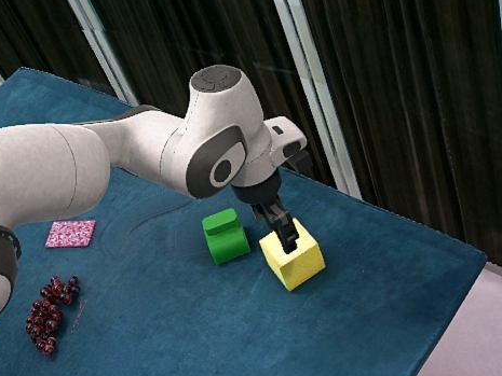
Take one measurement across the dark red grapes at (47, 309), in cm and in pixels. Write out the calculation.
Real span ≈ 5.5 cm
Edge pixels: (32, 303), (62, 316)
Apparent span = √((62 - 32)² + (316 - 303)²) = 33 px
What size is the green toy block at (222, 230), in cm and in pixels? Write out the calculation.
Real span ≈ 8.1 cm
Edge pixels: (216, 213), (233, 257)
Apparent span = √((233 - 216)² + (257 - 213)²) = 47 px
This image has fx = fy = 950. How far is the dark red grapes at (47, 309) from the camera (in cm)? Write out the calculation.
Depth = focal length · real span / apparent span = 950 · 5.5 / 33 = 158.3 cm
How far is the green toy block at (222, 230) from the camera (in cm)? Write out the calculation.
Depth = focal length · real span / apparent span = 950 · 8.1 / 47 = 163.7 cm
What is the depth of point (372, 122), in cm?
210.0
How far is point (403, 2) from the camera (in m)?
1.733
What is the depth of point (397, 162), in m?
2.164
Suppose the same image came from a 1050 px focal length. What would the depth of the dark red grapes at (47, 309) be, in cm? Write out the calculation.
Depth = focal length · real span / apparent span = 1050 · 5.5 / 33 = 175.0 cm
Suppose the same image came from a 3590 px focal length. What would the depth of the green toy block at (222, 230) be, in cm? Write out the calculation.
Depth = focal length · real span / apparent span = 3590 · 8.1 / 47 = 618.7 cm
